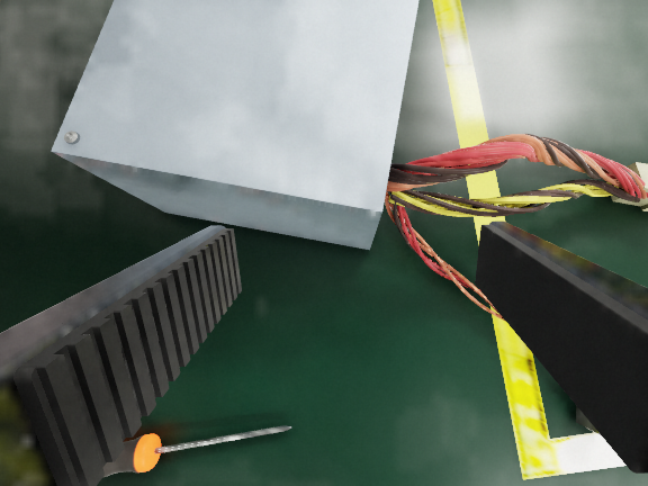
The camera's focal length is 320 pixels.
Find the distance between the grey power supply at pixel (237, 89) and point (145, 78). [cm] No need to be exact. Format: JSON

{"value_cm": 4}

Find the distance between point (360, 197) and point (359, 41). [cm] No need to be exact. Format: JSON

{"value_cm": 8}

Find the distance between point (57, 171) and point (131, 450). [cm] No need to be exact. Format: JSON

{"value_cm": 19}

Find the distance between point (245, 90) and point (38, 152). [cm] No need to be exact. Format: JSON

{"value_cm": 19}

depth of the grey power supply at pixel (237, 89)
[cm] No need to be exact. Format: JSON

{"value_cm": 15}

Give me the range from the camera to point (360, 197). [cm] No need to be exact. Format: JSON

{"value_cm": 13}

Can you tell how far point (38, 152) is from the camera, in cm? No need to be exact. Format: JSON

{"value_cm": 25}

